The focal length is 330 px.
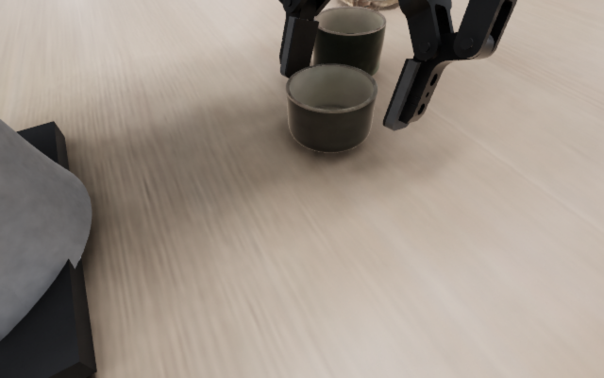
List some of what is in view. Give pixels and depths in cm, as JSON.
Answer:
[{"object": "dark grey-green cup", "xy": [328, 107], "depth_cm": 24.2}]

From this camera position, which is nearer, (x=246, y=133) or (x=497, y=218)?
(x=497, y=218)

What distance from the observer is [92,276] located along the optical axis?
0.520 ft

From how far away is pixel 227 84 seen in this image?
0.906 feet

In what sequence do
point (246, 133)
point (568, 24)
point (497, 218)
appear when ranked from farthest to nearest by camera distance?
point (568, 24) → point (246, 133) → point (497, 218)

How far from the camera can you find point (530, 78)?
0.270 metres

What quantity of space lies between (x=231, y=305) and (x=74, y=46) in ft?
1.098

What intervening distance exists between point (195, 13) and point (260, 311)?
14.52 inches

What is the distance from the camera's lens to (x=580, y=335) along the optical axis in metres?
0.135

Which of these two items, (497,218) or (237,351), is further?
(497,218)

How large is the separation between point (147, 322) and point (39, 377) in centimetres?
3.8

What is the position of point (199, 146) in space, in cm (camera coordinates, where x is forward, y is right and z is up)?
(22.3, -6.9, 2.9)

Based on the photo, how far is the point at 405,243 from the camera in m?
0.167

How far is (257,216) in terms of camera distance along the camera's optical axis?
180 mm

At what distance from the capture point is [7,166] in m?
0.131

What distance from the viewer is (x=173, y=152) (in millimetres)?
219

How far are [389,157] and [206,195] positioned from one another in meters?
0.115

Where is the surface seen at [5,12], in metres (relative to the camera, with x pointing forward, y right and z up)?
(0.404, -0.362, 0.215)
